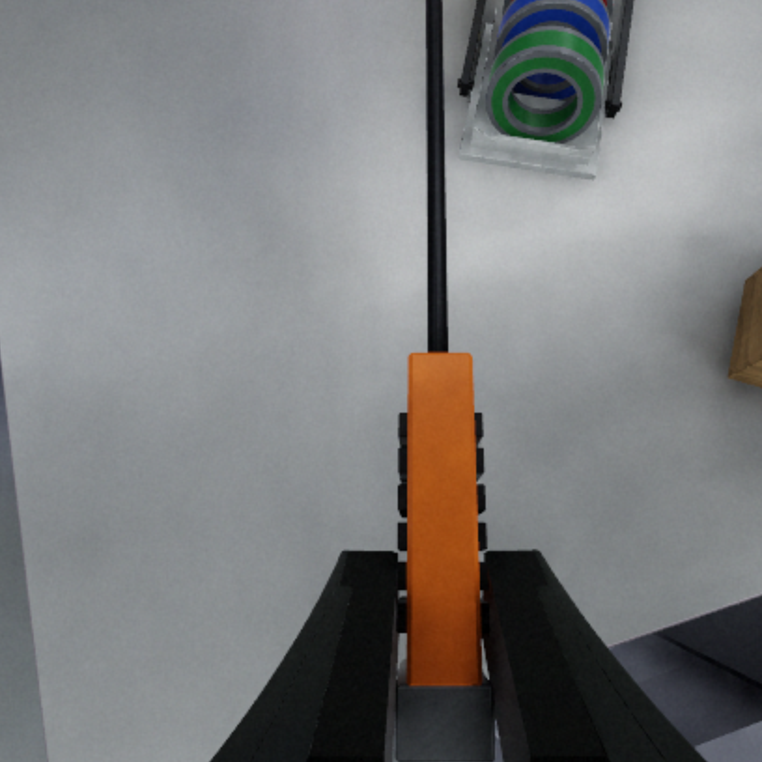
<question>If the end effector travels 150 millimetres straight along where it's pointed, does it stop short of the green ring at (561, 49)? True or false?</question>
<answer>false</answer>
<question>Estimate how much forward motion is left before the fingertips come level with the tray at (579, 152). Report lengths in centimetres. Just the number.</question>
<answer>15.0</answer>
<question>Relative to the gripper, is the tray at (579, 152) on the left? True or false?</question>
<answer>false</answer>
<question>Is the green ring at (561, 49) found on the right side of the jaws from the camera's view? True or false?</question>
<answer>true</answer>
